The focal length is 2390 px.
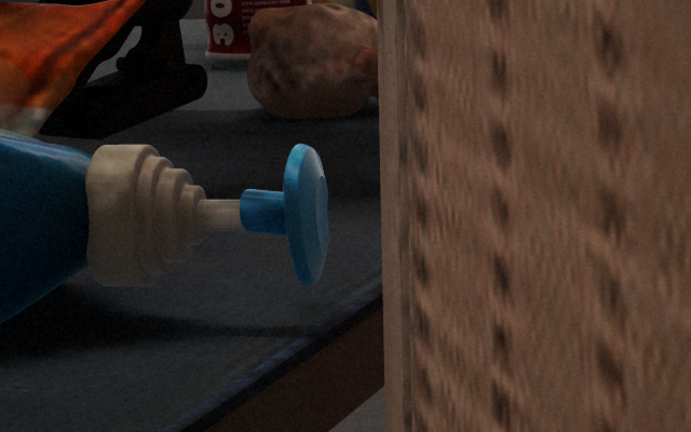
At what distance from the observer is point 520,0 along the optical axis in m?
0.354

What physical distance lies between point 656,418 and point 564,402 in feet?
0.156

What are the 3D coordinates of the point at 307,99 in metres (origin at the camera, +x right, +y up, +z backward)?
(-0.016, 0.048, -0.997)

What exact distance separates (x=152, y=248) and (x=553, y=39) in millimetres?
266

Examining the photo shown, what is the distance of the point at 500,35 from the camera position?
1.210 feet

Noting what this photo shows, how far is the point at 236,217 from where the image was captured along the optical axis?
0.592 metres

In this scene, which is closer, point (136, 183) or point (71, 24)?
point (136, 183)

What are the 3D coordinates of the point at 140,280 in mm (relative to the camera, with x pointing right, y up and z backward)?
(-51, -16, -594)

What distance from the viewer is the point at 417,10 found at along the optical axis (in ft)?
1.423

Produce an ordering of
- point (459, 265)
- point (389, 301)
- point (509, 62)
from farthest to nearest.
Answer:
point (389, 301) → point (459, 265) → point (509, 62)

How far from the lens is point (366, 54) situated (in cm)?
98.7

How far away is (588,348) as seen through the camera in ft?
1.065

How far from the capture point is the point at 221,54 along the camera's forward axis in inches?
47.42

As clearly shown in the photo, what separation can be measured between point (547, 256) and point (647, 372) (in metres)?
0.052

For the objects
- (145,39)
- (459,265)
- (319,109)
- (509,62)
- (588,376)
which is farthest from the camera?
(319,109)

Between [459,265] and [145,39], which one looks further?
[145,39]

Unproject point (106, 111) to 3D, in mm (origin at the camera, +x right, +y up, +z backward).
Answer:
(-77, 34, -773)

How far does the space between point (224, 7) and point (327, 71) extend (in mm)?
221

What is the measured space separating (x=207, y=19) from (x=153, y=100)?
1.400ft

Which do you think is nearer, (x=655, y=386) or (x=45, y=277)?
(x=655, y=386)

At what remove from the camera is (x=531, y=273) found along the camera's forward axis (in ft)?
1.168

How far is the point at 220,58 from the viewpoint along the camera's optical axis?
1205 millimetres

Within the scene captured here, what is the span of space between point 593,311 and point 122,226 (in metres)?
0.277
